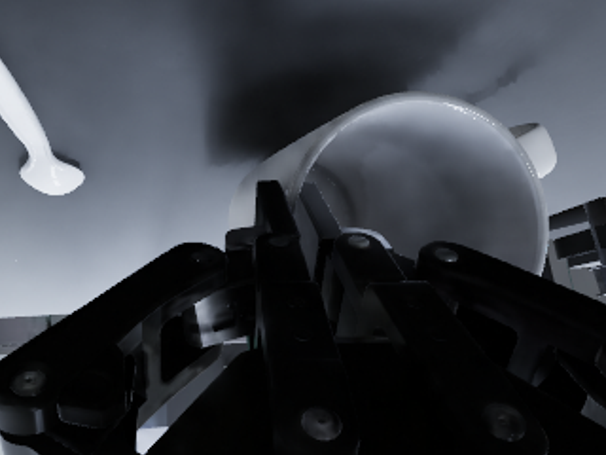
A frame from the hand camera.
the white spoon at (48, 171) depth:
239 mm
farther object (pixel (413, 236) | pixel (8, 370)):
pixel (413, 236)
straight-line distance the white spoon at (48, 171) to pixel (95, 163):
28 mm
